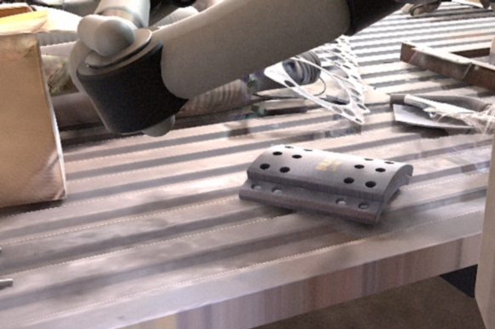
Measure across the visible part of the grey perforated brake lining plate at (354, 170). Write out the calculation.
Real span ≈ 20.2 cm
Opposite edges: (253, 161), (394, 183)
Apparent span = √((394 - 253)² + (183 - 161)²) = 143 px
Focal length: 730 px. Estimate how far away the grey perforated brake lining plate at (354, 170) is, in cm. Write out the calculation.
Depth = focal length × real span / apparent span = 730 × 20.2 / 143 = 103.1 cm
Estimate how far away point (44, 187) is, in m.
0.998
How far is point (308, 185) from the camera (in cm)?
98.5
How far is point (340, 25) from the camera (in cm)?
64.9
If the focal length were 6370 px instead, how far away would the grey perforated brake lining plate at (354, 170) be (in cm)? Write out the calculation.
Depth = focal length × real span / apparent span = 6370 × 20.2 / 143 = 899.8 cm
